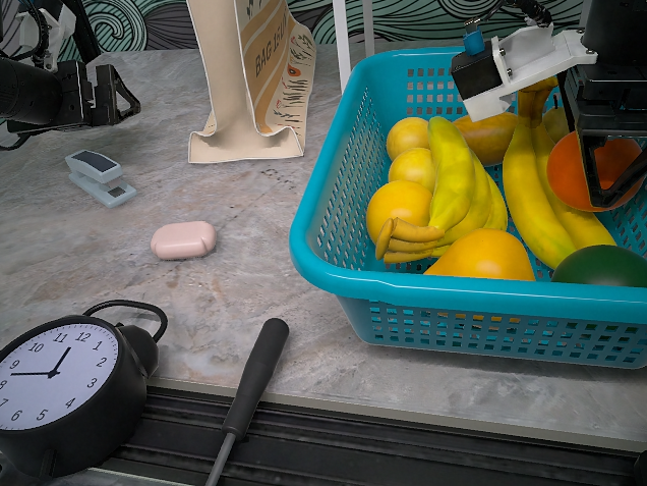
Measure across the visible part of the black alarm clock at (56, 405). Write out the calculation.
Actual size ≈ 12.5 cm
Opposite edges: (34, 476), (87, 309)
Apparent size = √((87 − 34)² + (476 − 309)²) = 175 px
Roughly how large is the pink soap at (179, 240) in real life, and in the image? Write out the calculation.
Actual size ≈ 6.1 cm
Opposite edges: (150, 243), (216, 237)
Apparent size = √((216 − 150)² + (243 − 237)²) = 66 px
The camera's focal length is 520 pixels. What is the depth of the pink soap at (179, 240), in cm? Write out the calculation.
Depth = focal length × actual size ÷ apparent size = 520 × 6.1 ÷ 66 = 48.1 cm
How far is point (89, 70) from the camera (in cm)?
93.7
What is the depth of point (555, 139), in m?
0.49
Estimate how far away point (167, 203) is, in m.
0.57
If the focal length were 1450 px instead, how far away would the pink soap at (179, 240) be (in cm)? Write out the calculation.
Depth = focal length × actual size ÷ apparent size = 1450 × 6.1 ÷ 66 = 134.0 cm
